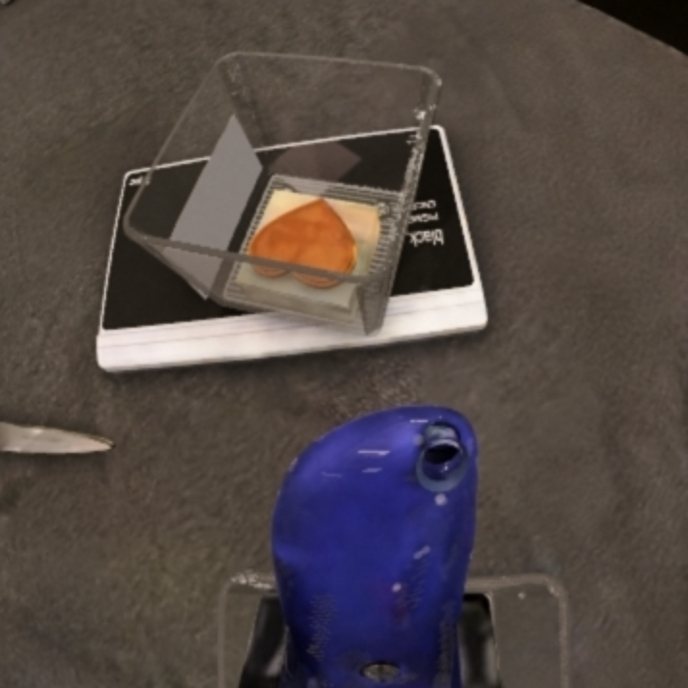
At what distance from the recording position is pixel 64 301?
0.939ft

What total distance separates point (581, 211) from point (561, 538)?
6.74 inches

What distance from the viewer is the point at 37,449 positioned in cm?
24.8

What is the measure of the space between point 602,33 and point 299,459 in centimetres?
39.4

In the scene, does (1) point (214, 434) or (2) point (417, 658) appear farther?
(1) point (214, 434)

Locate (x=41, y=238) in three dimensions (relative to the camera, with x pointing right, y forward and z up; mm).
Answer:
(-198, 306, 60)

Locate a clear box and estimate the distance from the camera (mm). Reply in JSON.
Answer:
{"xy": [257, 126], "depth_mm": 243}

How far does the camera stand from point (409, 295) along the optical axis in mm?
241

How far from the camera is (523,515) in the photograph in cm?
21.5

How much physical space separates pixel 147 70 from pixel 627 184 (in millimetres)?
351

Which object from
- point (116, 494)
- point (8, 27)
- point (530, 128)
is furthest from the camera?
point (8, 27)

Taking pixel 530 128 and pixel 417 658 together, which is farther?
pixel 530 128

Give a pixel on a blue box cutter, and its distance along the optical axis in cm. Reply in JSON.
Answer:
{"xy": [378, 640], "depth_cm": 8.4}

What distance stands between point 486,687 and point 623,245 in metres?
0.243

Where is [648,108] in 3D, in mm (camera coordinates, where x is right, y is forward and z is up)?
(198, 283, 149)

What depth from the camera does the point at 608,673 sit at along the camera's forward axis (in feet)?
0.602

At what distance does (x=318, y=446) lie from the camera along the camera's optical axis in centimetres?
7.1

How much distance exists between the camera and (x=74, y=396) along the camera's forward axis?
265 mm

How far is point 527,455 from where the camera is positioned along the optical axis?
22.4 centimetres
